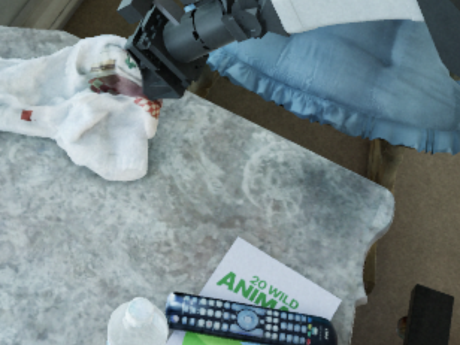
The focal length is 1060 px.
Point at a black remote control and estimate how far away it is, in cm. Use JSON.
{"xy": [238, 320], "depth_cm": 126.6}
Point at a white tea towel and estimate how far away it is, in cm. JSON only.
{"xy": [8, 94], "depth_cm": 137.9}
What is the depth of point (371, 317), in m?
1.988
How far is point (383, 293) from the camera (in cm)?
202.2
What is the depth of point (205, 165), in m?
1.425
